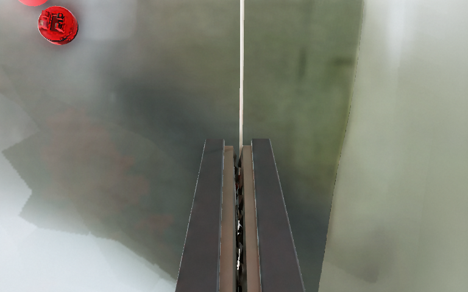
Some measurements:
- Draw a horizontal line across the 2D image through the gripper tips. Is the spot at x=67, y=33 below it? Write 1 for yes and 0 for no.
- 0
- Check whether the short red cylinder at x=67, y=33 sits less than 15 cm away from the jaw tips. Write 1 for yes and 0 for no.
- 1
